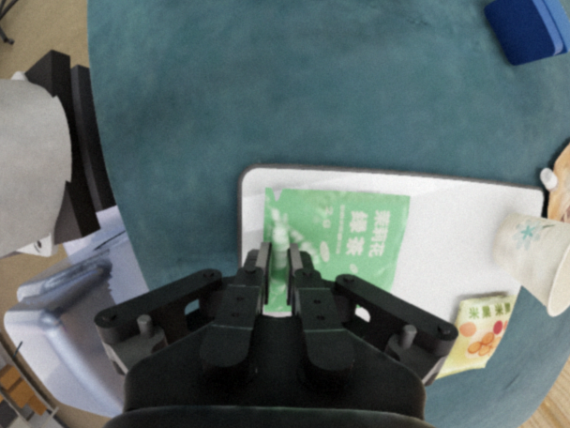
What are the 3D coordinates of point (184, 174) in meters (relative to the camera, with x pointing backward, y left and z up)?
(-0.172, 0.072, 0.028)

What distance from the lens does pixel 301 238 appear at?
0.515ft

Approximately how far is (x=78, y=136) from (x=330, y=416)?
250mm

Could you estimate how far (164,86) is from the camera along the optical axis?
0.155 metres

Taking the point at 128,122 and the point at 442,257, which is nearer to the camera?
the point at 128,122

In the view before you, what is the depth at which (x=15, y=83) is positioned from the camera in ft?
0.350

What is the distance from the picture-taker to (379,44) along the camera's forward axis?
147 mm

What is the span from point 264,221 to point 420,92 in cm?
14.5

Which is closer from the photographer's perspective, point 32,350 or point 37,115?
point 37,115

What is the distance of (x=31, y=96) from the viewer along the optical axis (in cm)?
11.3

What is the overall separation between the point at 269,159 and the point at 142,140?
0.322 feet

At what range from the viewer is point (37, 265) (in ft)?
3.444

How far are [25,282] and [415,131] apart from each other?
62.2cm

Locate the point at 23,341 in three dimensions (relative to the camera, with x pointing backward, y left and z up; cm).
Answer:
(-19.9, 38.0, -19.5)

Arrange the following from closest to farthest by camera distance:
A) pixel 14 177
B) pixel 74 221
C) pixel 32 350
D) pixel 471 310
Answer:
1. pixel 14 177
2. pixel 74 221
3. pixel 471 310
4. pixel 32 350

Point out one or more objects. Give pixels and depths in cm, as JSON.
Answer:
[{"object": "paper cup", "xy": [552, 278], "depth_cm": 10.1}, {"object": "brown spout pouch", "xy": [559, 195], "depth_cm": 15.7}, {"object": "blue box", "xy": [505, 35], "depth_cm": 12.3}]

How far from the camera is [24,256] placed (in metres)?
1.041

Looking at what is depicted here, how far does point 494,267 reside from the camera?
0.607 ft
